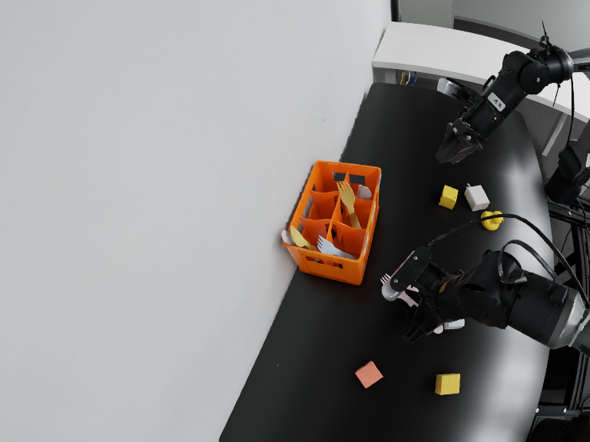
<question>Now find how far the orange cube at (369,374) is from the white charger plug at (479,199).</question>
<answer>439 millimetres</answer>
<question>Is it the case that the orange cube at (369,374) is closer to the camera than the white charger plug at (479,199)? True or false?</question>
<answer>True</answer>
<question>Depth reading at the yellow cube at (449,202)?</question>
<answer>495 millimetres</answer>
